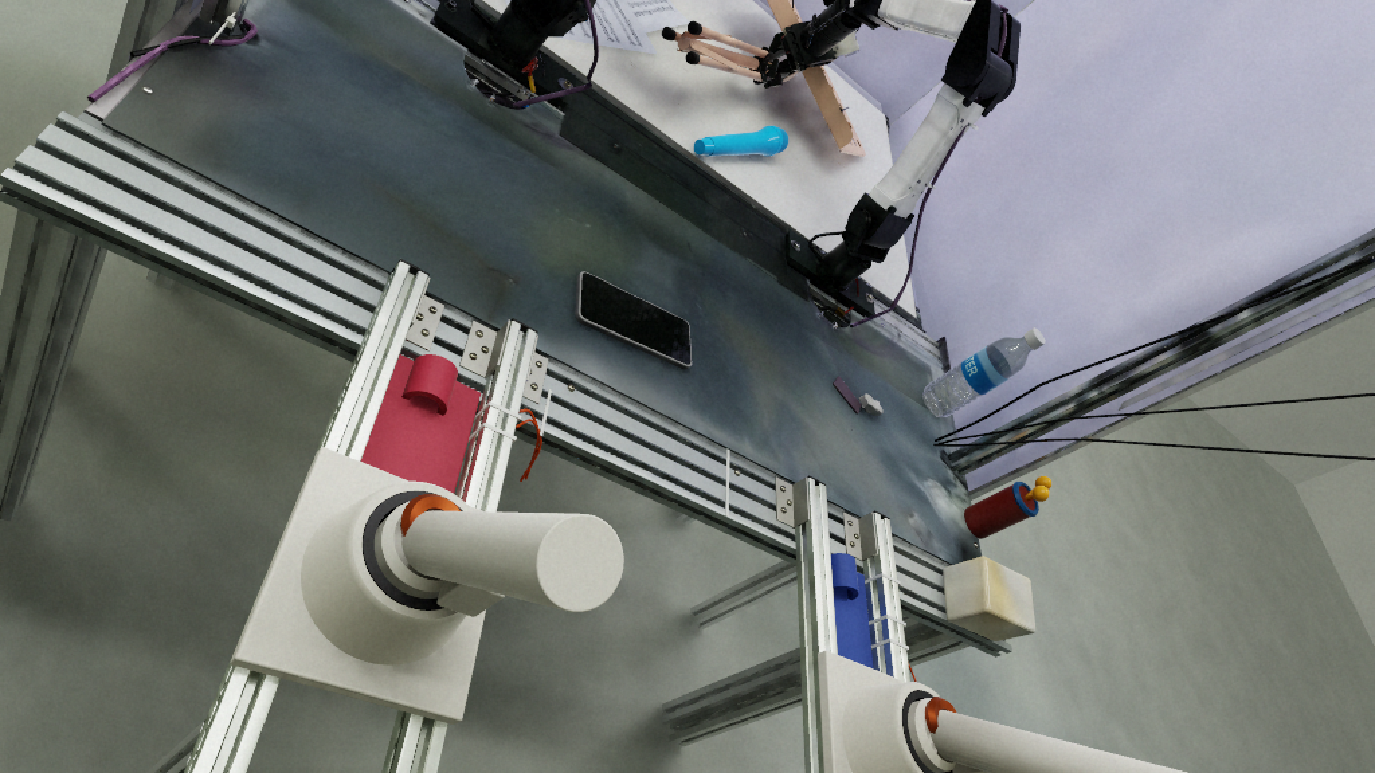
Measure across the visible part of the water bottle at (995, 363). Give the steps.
Physical size ≈ 21.4 cm
Edges: (927, 408), (1041, 333)
Apparent size = √((1041 - 927)² + (408 - 333)²) = 136 px
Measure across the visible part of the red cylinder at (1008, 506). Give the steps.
Physical size ≈ 13.2 cm
Edges: (967, 525), (1049, 488)
Apparent size = √((1049 - 967)² + (525 - 488)²) = 90 px
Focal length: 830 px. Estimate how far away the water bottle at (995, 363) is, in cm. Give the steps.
Depth = focal length · physical size / apparent size = 830 · 21.4 / 136 = 130.6 cm
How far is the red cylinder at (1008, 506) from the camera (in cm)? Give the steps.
Depth = focal length · physical size / apparent size = 830 · 13.2 / 90 = 121.7 cm
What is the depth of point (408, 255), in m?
0.84
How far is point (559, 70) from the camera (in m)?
1.16
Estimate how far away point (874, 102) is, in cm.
202.0
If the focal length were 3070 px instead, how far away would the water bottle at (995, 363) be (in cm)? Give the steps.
Depth = focal length · physical size / apparent size = 3070 · 21.4 / 136 = 483.1 cm
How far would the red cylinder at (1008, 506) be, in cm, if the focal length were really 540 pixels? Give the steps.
Depth = focal length · physical size / apparent size = 540 · 13.2 / 90 = 79.2 cm
